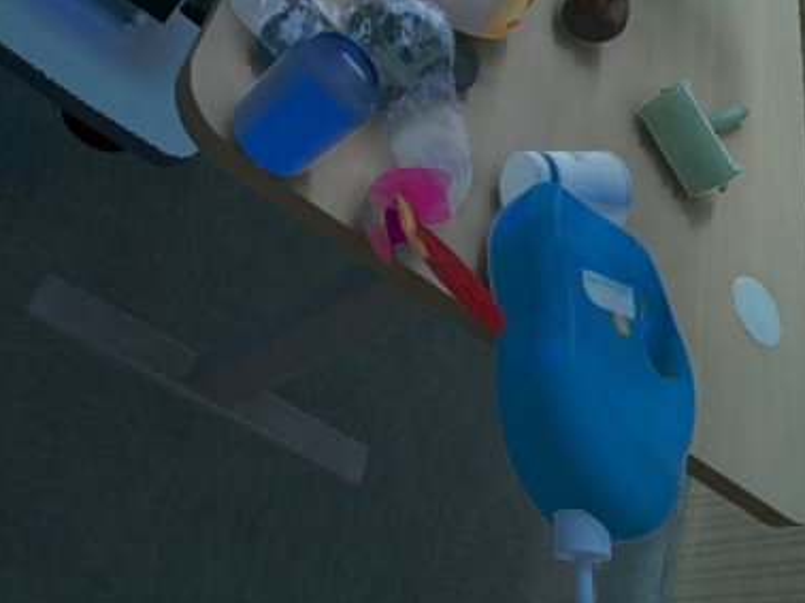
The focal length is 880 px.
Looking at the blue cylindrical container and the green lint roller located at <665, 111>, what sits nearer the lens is the blue cylindrical container.
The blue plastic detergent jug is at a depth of 58.4cm.
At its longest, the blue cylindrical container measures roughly 9.8cm.
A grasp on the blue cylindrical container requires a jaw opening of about 6.3cm.
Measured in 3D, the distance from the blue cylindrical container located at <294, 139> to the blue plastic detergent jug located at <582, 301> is 22.2cm.
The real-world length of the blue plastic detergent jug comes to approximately 21.9cm.
